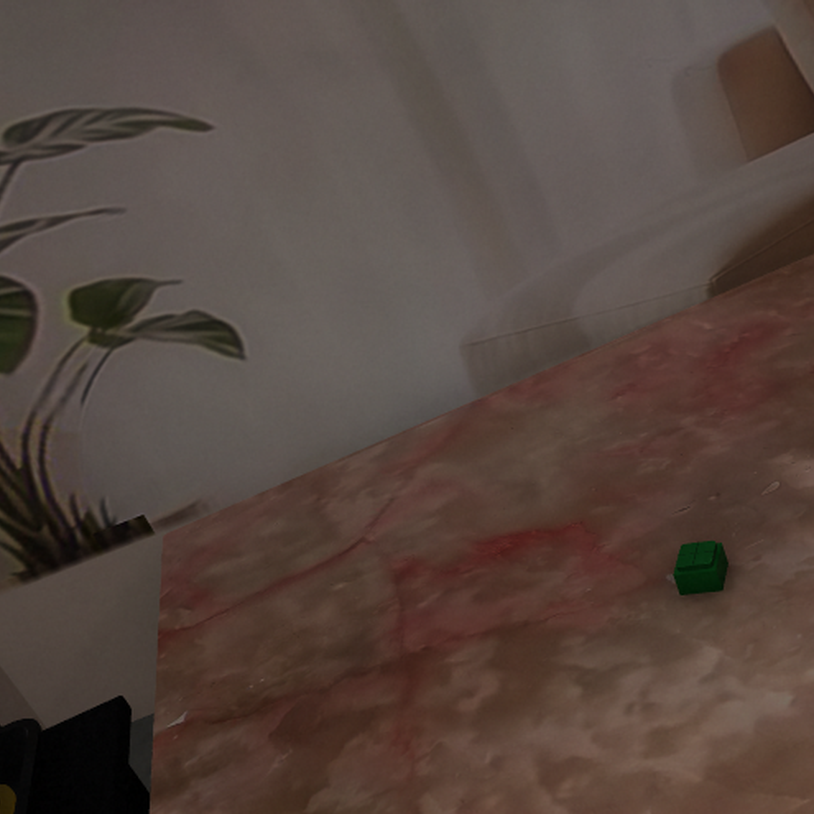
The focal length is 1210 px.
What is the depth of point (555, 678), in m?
0.84
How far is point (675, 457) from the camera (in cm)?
103.1
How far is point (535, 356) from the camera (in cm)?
126.8
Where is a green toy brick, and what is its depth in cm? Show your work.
Position in the image: (691, 571)
Edges: (674, 570), (728, 564)
Size in the image = √((728 - 674)² + (570 - 564)²) = 54 px
True size ≈ 4.1 cm
Distance from the camera = focal length × true size / size in the image = 1210 × 4.1 / 54 = 91.9 cm
